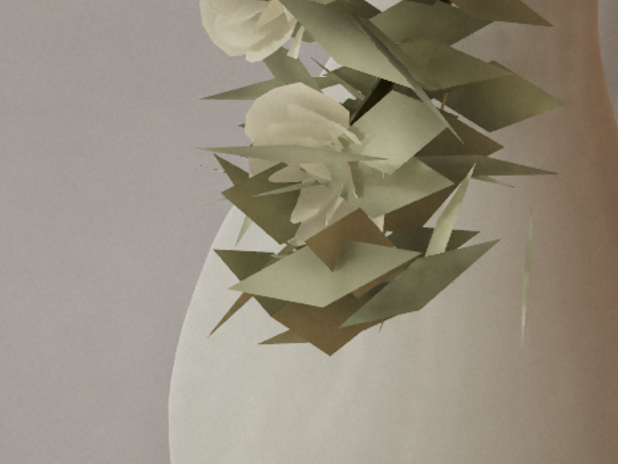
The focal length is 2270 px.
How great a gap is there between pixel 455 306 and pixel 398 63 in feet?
0.471

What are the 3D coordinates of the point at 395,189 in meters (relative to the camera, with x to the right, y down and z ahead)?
(0.012, -0.006, 0.312)

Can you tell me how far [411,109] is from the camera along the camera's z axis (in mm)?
308

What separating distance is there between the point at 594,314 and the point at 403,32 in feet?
0.365

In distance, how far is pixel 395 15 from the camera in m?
0.359

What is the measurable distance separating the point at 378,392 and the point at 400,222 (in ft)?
0.373

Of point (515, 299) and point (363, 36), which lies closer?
point (363, 36)

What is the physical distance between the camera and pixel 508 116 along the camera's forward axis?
0.371 m

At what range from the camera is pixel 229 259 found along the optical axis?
0.343m

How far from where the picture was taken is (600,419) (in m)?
0.460

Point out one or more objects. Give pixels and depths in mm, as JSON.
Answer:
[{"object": "flower bouquet", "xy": [295, 188], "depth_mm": 318}]

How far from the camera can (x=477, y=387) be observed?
445 millimetres

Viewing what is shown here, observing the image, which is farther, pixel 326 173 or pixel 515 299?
pixel 515 299

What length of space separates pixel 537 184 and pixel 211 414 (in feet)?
0.315

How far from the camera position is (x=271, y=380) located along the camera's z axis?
18.14 inches

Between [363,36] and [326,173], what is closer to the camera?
[363,36]

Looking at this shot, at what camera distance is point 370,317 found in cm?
30.4

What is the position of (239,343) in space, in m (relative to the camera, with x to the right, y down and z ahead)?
(-0.014, 0.023, 0.467)
